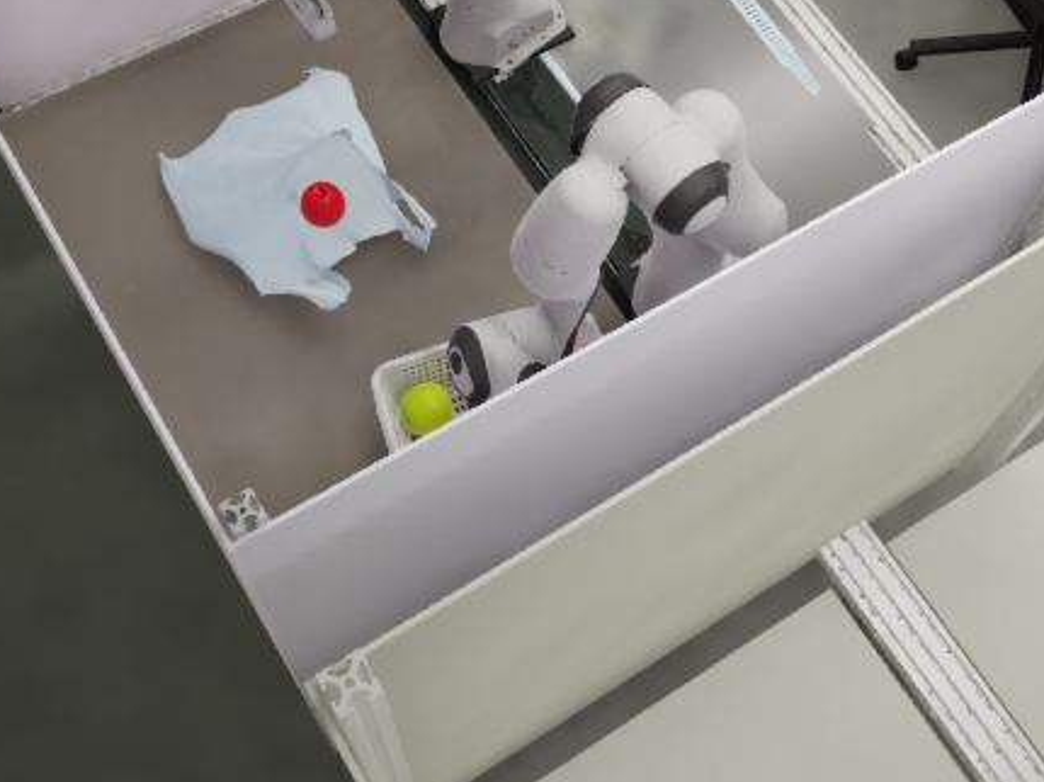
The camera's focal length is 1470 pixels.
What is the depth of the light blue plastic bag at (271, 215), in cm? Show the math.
Physical span ~ 30.9 cm
Edge pixels: (212, 252), (378, 150)
Apparent span = sqrt((378 - 212)**2 + (252 - 150)**2) = 195 px
Distance = focal length * physical span / apparent span = 1470 * 30.9 / 195 = 232.9 cm
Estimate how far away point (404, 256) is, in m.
2.40
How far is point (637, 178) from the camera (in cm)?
172.8
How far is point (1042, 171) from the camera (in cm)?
173.7
